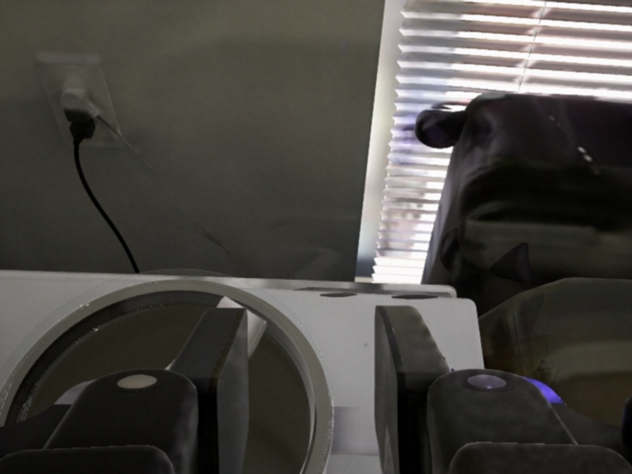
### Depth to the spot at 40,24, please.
It's roughly 66.3 cm from the lens.

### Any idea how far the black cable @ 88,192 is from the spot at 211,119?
approx 16.8 cm

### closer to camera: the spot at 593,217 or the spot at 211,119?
The spot at 593,217 is closest.

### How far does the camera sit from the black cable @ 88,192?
Its depth is about 77.2 cm.

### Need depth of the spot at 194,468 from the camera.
7.5 cm from the camera.

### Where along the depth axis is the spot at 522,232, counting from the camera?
It's 60.0 cm away.

